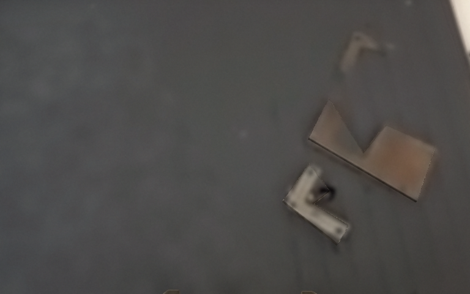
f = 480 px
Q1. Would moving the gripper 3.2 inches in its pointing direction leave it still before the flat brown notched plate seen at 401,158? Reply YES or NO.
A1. NO

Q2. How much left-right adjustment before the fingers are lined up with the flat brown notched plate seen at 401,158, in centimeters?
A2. right 5.1

